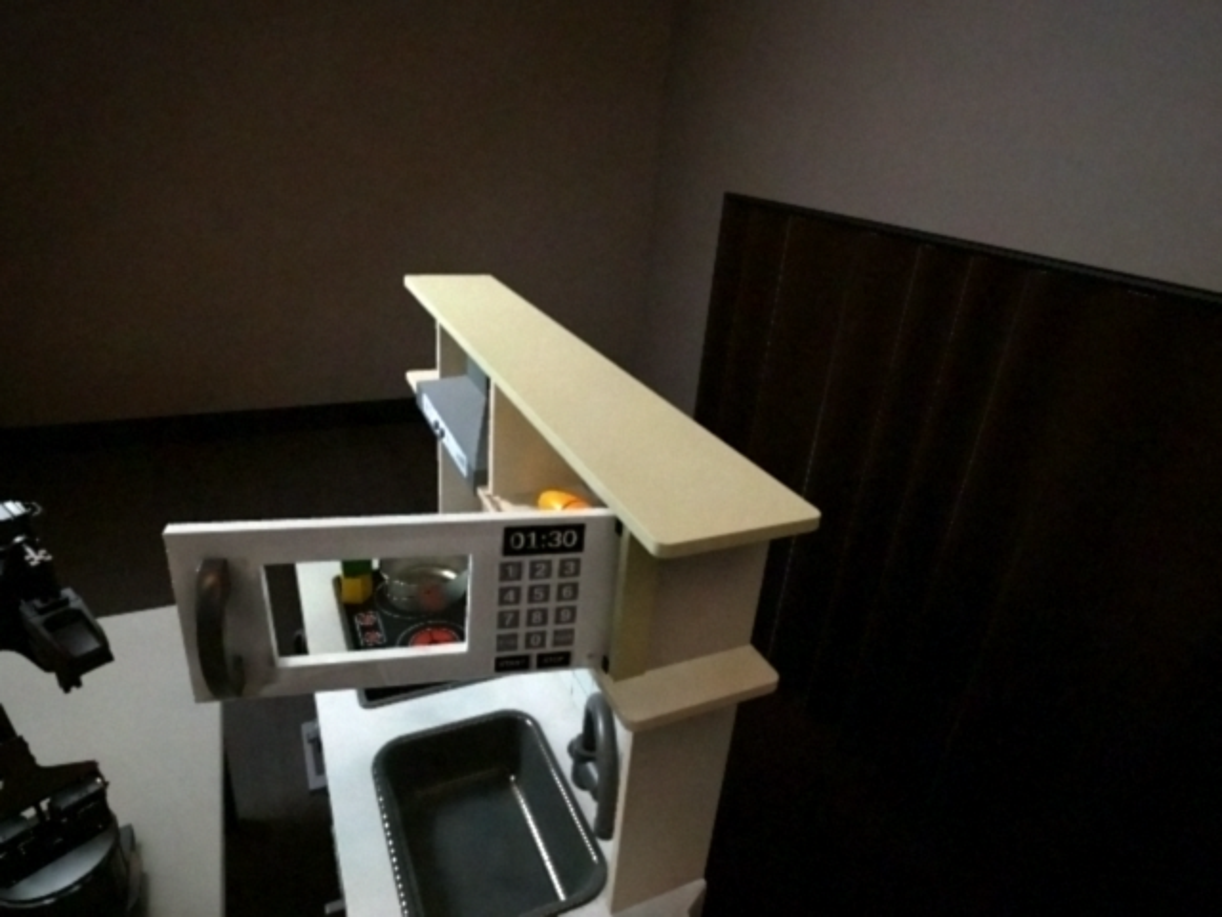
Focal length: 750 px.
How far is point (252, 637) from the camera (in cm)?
45.2
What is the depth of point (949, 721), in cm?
136.3
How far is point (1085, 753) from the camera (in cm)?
111.0
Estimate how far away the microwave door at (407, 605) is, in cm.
45.1
